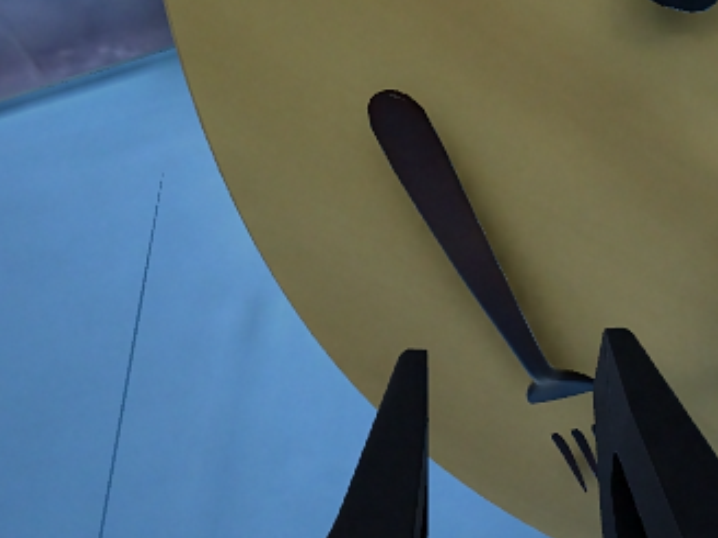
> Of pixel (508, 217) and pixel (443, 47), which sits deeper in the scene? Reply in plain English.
Ranking pixel (508, 217) and pixel (443, 47) by depth, the farther comes out as pixel (508, 217).
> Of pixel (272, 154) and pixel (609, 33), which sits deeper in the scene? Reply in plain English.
Ranking pixel (272, 154) and pixel (609, 33) by depth, the farther comes out as pixel (272, 154).
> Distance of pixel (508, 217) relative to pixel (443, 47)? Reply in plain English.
The 3D distance between pixel (443, 47) and pixel (508, 217) comes to 0.047 meters.
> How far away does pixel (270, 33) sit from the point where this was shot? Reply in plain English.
The distance between the lens and pixel (270, 33) is 0.176 meters.
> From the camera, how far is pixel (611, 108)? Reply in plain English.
The z-distance from the camera to pixel (611, 108) is 0.182 meters.
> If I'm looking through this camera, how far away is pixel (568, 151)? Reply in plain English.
Measured from the camera, pixel (568, 151) is 0.191 meters away.
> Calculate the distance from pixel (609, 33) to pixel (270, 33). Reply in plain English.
From pixel (609, 33) to pixel (270, 33) it is 0.062 meters.
